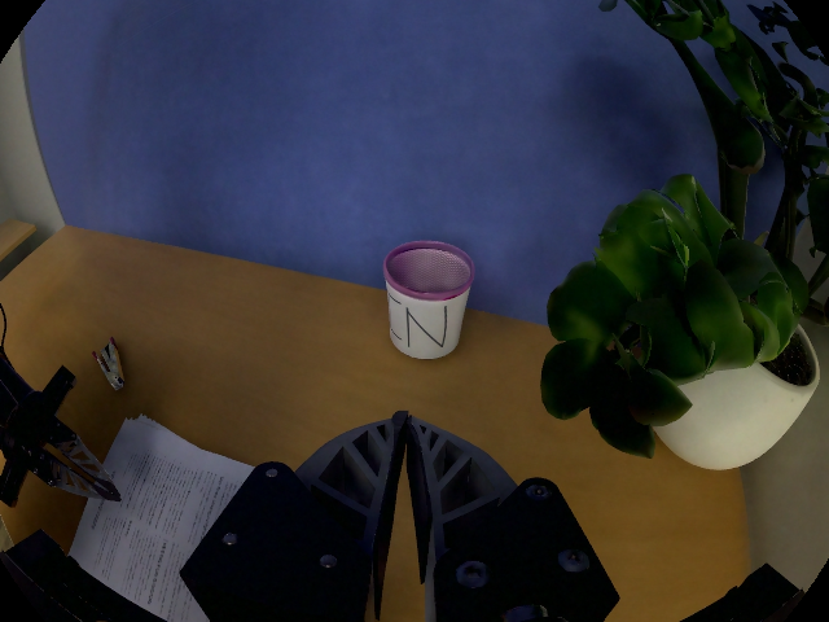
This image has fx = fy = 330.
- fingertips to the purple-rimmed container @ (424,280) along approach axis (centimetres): 27.5
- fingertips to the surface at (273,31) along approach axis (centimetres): 19.0
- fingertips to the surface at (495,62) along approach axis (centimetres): 15.8
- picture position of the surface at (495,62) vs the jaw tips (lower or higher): higher
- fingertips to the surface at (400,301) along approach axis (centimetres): 19.6
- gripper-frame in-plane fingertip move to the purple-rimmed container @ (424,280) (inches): 0.6 right and 1.5 up
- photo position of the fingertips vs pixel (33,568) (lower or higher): higher
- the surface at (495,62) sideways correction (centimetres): 7.5 right
